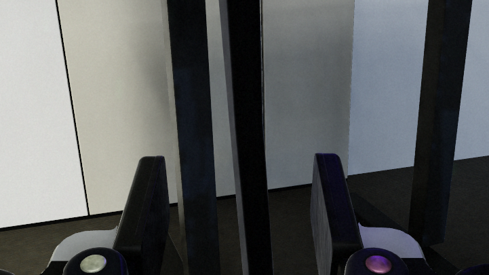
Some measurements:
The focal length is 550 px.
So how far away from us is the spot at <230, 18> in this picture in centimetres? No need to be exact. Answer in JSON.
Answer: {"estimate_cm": 14}
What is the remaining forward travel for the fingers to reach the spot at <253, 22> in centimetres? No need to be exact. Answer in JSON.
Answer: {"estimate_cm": 2}
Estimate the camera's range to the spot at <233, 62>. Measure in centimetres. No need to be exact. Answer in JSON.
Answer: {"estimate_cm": 15}
